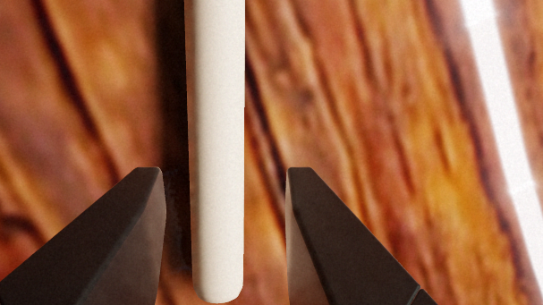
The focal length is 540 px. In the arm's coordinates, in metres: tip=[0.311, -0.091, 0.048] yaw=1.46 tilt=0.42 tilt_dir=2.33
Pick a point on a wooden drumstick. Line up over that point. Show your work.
Wooden drumstick: pixel (208, 147)
Going straight down, the gripper lands at: (177, 123)
Gap right in the picture ~ 0.005 m
Gap up in the picture ~ -0.002 m
Picture right, in the arm's axes = (cos(yaw), sin(yaw)) = (cos(1.46), sin(1.46)) = (0.111, 0.994)
Picture up, in the arm's axes = (-sin(yaw), cos(yaw)) = (-0.994, 0.111)
Move = gap right * picture right + gap up * picture up = 0.005 * (0.111, 0.994) + (-0.002) * (-0.994, 0.111) = (0.003, 0.005) m
Target = tip + move = (0.311, -0.091) + (0.003, 0.005) = (0.314, -0.086) m
Length of the move = sqrt(0.003**2 + 0.005**2) = 0.006 m
Lined up before moving (within 0.02 m)? 0.006 < 0.02, so yes
